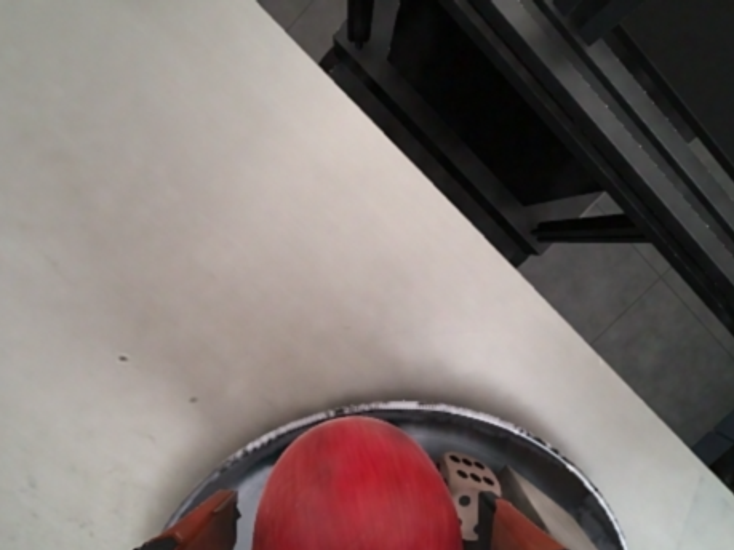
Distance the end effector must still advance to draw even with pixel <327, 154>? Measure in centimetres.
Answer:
roughly 1.9 cm
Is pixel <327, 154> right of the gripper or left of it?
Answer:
left
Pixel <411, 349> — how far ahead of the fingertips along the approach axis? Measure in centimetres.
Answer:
roughly 3.2 cm
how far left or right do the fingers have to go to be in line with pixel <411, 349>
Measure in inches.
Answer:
right by 1.1 in
